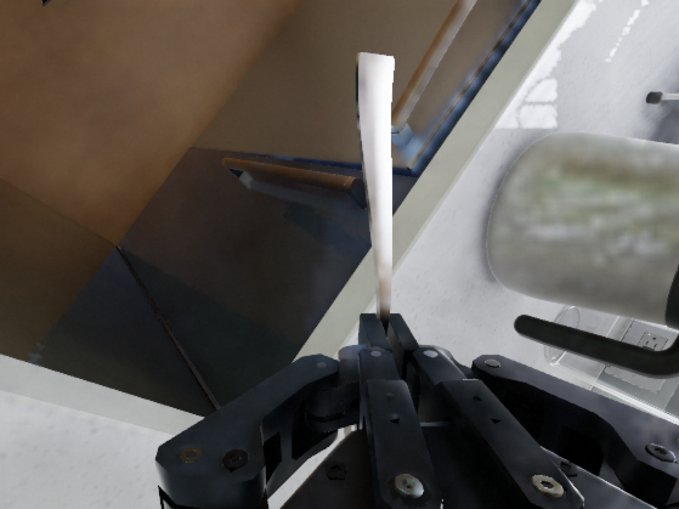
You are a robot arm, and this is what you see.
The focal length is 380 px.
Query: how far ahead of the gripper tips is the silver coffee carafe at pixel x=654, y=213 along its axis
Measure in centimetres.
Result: 9.2 centimetres
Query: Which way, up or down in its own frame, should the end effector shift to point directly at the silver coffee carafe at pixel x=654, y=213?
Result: up
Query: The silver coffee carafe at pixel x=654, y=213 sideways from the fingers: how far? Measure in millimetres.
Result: 200 millimetres right
